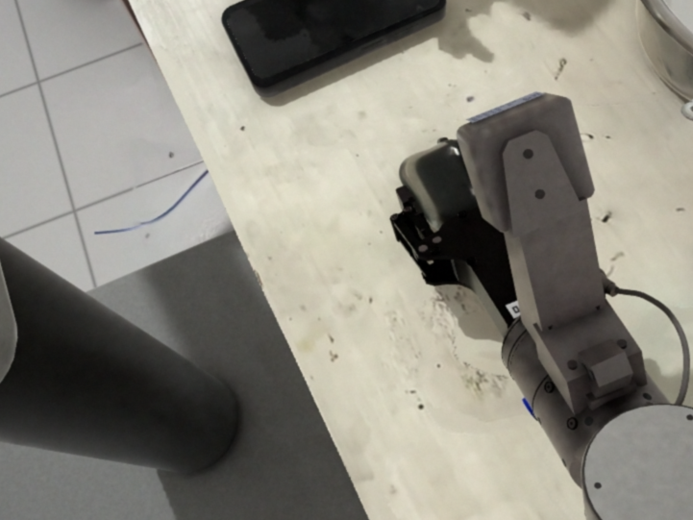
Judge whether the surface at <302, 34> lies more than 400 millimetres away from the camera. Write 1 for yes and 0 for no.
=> 1
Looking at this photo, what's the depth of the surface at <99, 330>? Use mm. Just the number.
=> 575
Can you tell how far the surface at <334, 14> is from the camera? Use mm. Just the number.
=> 573
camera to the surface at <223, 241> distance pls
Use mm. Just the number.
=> 1076
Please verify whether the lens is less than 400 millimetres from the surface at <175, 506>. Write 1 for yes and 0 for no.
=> 0
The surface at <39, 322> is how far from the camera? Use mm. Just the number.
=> 481
